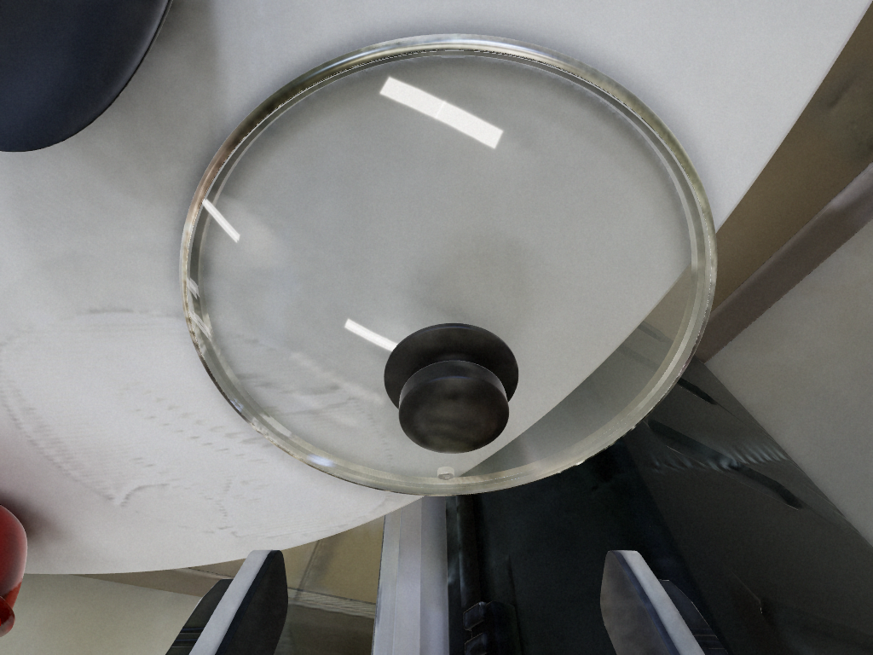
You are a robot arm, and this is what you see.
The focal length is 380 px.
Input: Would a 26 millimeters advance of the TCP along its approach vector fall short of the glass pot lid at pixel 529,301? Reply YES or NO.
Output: YES
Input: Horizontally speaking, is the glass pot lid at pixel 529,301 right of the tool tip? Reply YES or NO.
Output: YES
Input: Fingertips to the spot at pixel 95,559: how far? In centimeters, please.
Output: 38.5 centimeters
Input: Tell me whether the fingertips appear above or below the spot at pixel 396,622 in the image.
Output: above
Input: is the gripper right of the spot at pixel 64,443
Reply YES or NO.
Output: YES
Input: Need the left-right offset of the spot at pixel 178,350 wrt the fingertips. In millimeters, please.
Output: left: 137 millimeters
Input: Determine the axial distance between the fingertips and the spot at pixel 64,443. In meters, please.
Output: 0.126 meters
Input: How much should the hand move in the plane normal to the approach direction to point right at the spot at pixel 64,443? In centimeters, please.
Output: left: 23.5 centimeters; down: 4.4 centimeters
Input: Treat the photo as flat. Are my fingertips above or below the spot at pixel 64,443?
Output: below
